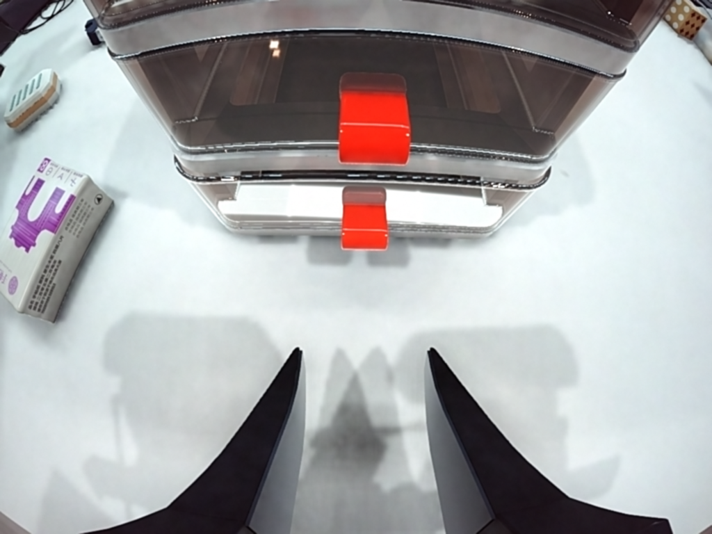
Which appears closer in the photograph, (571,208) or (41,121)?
(571,208)

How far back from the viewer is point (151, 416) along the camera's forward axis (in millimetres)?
122

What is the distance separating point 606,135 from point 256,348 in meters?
0.248

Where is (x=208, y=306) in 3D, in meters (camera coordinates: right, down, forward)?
(-0.063, 0.017, 0.138)

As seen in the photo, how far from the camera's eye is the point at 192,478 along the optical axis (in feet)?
0.375

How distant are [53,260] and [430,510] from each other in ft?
0.664

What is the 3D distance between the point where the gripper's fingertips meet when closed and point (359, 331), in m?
0.032

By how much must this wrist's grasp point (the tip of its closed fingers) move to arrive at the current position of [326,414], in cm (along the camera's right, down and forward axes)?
(-1.4, 2.7, 2.1)

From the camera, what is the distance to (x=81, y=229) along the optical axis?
5.31 inches

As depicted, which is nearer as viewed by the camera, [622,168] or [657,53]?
[622,168]

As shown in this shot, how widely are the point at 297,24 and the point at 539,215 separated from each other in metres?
0.148

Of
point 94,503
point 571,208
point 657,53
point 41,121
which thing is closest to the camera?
point 94,503

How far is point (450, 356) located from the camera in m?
0.134

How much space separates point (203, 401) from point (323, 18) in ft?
0.450

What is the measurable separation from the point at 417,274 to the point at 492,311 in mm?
37

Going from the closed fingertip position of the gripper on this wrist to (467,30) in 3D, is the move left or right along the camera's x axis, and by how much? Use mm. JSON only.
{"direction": "right", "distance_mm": 19}

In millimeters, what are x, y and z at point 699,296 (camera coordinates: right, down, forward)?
(223, 19, 145)

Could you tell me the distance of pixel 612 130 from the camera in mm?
183

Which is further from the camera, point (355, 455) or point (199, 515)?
point (355, 455)

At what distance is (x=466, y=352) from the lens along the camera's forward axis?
0.135m

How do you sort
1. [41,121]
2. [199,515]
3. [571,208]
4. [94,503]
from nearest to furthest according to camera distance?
[199,515]
[94,503]
[571,208]
[41,121]

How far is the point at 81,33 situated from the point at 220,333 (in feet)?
1.216

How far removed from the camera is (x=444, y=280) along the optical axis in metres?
0.145

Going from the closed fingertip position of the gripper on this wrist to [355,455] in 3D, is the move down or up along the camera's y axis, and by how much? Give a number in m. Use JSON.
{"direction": "down", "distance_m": 0.043}

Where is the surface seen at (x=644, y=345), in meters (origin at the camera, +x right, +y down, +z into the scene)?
(0.153, 0.042, 0.135)

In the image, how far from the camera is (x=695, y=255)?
0.154 metres

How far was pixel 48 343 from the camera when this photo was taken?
5.04 inches
